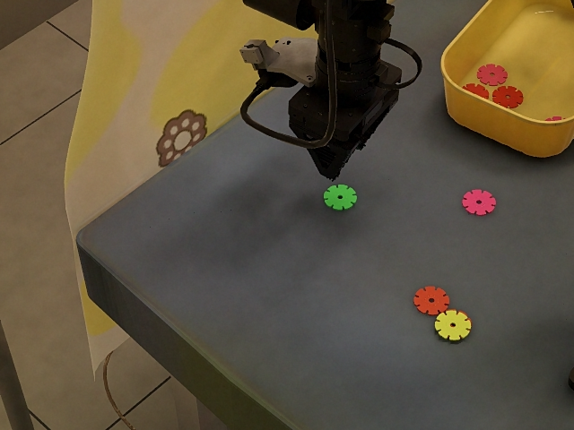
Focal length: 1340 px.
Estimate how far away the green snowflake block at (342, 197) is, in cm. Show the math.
Real size ≈ 3.3 cm
Edges: (323, 197), (356, 197)
Apparent size = 356 - 323 = 33 px
Distance = focal length * real size / apparent size = 1340 * 3.3 / 33 = 134.0 cm
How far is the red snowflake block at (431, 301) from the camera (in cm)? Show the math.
Real size ≈ 3.4 cm
Edges: (413, 301), (449, 301)
Apparent size = 449 - 413 = 36 px
Distance = focal length * real size / apparent size = 1340 * 3.4 / 36 = 126.6 cm
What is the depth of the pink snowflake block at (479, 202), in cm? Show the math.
Real size ≈ 3.4 cm
Edges: (462, 202), (495, 202)
Apparent size = 495 - 462 = 33 px
Distance = focal length * real size / apparent size = 1340 * 3.4 / 33 = 138.1 cm
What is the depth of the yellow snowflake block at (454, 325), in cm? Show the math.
Real size ≈ 3.3 cm
Edges: (435, 325), (470, 325)
Apparent size = 470 - 435 = 35 px
Distance = focal length * real size / apparent size = 1340 * 3.3 / 35 = 126.3 cm
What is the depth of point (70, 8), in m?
2.698
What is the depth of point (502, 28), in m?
1.497
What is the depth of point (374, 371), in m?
1.224
